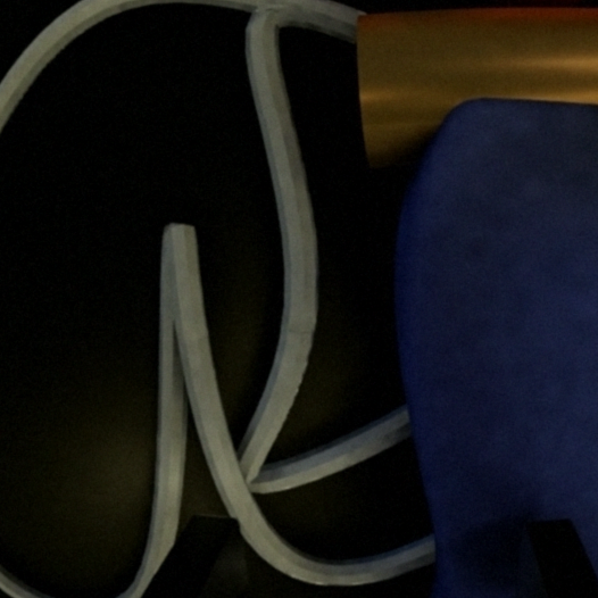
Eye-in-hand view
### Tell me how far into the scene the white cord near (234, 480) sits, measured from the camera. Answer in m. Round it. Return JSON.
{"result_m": 0.10}

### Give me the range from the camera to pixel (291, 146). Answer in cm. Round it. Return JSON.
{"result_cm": 9}

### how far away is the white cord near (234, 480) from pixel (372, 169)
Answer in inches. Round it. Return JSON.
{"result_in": 2}

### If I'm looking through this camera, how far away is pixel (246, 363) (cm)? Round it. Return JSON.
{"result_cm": 11}

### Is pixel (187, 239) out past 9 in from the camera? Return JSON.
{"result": false}

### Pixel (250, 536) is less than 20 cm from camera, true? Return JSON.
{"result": true}

